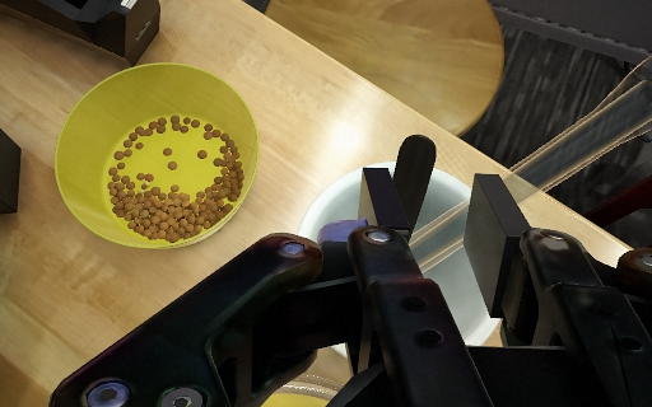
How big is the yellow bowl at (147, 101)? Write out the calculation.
Real span ≈ 12.1 cm
Opposite edges: (55, 155), (259, 155)
Span in the image = 259 - 55 = 204 px
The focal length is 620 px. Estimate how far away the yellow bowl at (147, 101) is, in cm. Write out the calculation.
Distance = focal length · real span / span in the image = 620 · 12.1 / 204 = 36.8 cm
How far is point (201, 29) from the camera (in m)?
0.451
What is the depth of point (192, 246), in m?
0.396
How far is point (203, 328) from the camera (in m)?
0.095
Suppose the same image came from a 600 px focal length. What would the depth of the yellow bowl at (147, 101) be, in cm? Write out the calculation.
Distance = focal length · real span / span in the image = 600 · 12.1 / 204 = 35.6 cm
